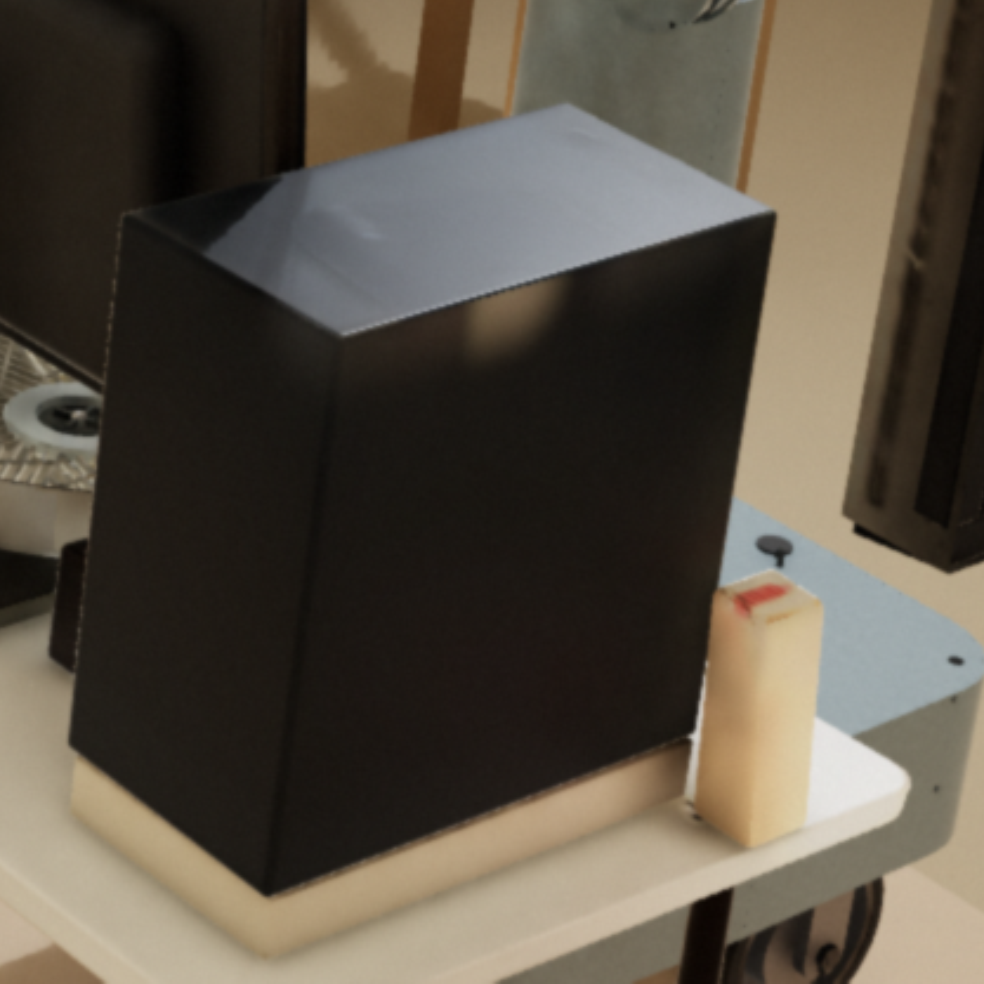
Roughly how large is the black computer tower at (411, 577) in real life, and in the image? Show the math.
Physical size ≈ 39.7 cm
Opposite edges: (377, 915), (457, 130)
Size in pixels = √((457 − 377)² + (915 − 130)²) = 789 px
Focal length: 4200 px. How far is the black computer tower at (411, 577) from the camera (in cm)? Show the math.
Depth = focal length × physical size / size in pixels = 4200 × 39.7 / 789 = 211.3 cm
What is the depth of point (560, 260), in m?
2.02
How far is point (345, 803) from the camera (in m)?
2.05
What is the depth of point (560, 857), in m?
2.17
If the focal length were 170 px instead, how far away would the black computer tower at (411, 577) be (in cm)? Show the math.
Depth = focal length × physical size / size in pixels = 170 × 39.7 / 789 = 8.6 cm
